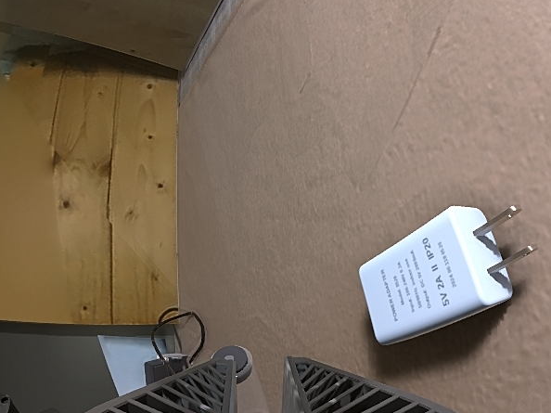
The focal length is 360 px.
Farther one, point (465, 81) or the white wall charger near (460, 245)?
point (465, 81)

Farther one, point (200, 270) or point (339, 24)?
point (200, 270)

Farther one, point (488, 187) or point (429, 68)?
point (429, 68)

Farther one, point (526, 151) or point (277, 16)?
point (277, 16)

Calculate the distance from the white wall charger near (460, 245) to point (488, 187). Give it in centimeters.
3.1

